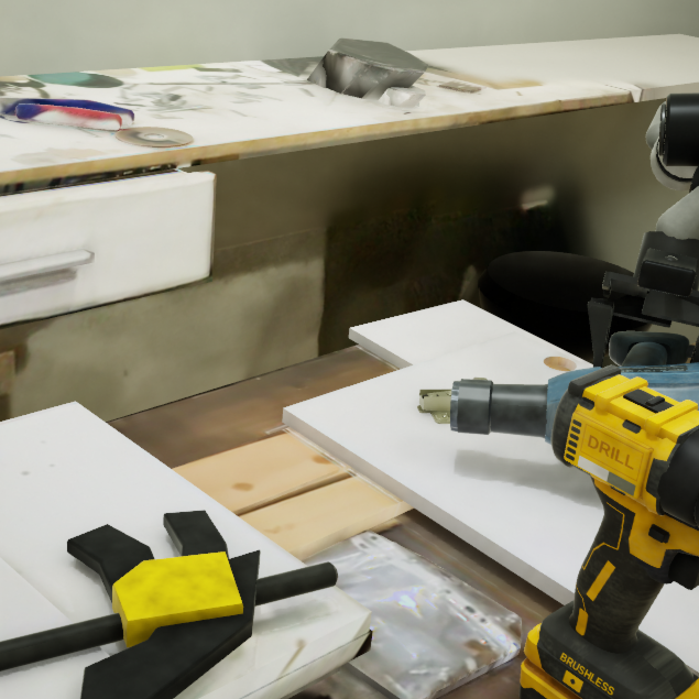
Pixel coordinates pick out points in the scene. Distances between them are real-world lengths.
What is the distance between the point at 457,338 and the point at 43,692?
0.72m

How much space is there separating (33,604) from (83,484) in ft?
0.51

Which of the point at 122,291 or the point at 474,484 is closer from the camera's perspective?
the point at 474,484

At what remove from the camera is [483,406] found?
859mm

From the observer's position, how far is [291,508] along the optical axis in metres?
0.85

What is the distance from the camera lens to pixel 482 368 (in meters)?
1.09

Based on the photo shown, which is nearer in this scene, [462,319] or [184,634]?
[184,634]

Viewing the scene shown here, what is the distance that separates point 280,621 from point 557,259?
1550 millimetres

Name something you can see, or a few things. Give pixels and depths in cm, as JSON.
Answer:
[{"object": "yellow black bar clamp", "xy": [210, 612], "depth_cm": 59.9}, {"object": "white drawer", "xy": [141, 224], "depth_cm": 107.3}, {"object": "white panel", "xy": [293, 681], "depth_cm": 63.9}, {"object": "dark grey angular block", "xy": [393, 79], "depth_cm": 136.6}, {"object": "round grinding disc", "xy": [127, 135], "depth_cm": 112.9}]

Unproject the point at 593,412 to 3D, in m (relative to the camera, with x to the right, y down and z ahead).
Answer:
(0.141, 0.036, 0.606)

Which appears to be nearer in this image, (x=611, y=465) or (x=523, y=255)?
(x=611, y=465)

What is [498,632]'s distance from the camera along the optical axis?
742 millimetres

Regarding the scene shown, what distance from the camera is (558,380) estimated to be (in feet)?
2.82

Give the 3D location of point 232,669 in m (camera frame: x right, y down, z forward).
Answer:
(-0.068, 0.186, 0.610)

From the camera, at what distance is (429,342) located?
3.842ft

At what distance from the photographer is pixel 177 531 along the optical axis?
2.281ft

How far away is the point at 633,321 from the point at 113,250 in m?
1.14

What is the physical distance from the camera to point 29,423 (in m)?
0.84
